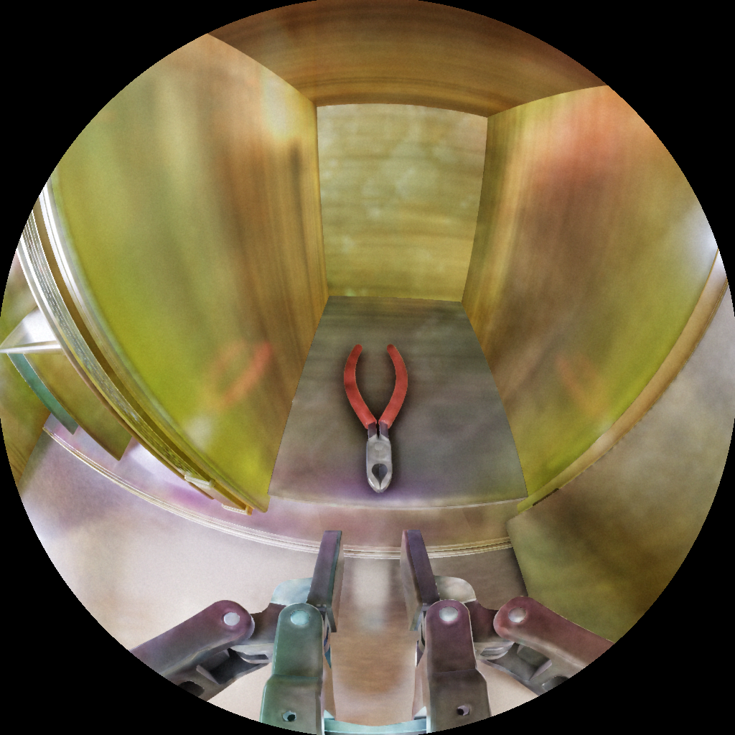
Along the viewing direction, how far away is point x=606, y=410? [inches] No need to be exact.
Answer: Around 3 inches.
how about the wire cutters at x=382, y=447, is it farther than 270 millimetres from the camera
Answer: no
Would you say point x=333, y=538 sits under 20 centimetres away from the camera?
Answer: yes
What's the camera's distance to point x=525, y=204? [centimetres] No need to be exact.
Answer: Roughly 13 centimetres.
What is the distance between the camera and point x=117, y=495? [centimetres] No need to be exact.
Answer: 12 centimetres.
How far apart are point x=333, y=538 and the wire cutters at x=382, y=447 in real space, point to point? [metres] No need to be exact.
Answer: I'd say 0.07 metres.
